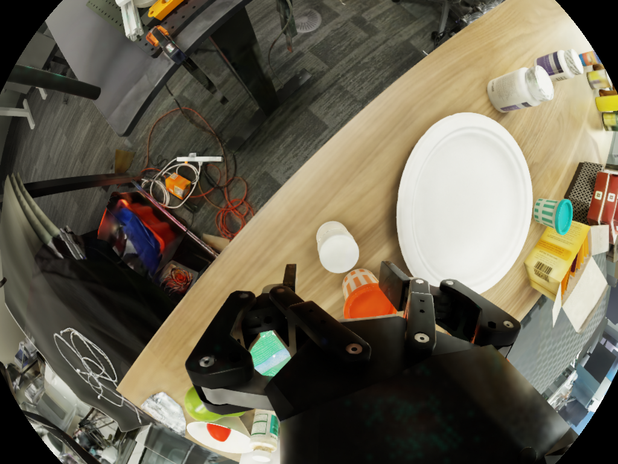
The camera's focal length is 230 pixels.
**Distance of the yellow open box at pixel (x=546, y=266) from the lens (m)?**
approximately 0.208 metres

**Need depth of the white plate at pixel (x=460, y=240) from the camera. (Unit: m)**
approximately 0.238 metres

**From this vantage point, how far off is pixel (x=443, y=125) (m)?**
approximately 0.187 metres

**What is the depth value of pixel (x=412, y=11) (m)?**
approximately 0.963 metres

